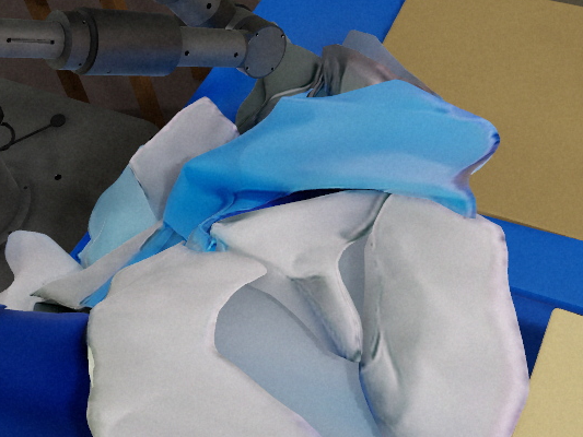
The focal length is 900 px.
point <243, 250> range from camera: 0.8 m
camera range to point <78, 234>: 1.4 m
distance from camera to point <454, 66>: 1.2 m
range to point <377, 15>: 1.3 m
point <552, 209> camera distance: 1.1 m
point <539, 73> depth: 1.2 m
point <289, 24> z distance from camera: 1.3 m
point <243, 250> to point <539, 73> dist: 0.6 m
